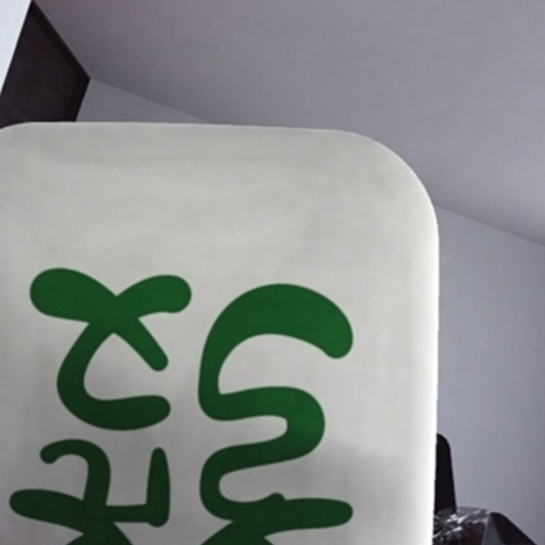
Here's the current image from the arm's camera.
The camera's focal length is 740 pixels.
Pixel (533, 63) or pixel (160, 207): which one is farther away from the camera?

pixel (533, 63)

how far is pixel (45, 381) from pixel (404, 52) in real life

1.530 meters

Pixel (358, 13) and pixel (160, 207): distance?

1.400 meters

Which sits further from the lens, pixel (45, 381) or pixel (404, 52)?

pixel (404, 52)

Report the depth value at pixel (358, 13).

1.417 meters

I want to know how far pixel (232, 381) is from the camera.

0.111 meters

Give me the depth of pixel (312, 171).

0.117 meters

